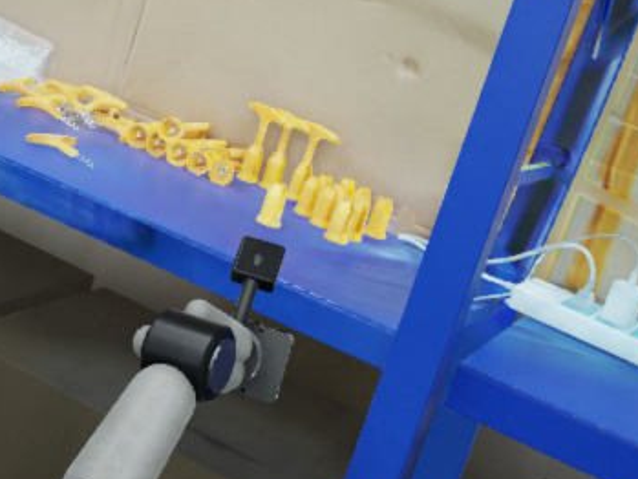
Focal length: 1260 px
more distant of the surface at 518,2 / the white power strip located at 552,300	The white power strip located at 552,300.
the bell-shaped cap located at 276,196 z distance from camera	163 cm.
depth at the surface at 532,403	132 cm.
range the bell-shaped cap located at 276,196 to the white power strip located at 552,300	37 cm.
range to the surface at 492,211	128 cm.
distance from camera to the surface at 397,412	134 cm.
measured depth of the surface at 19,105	182 cm.
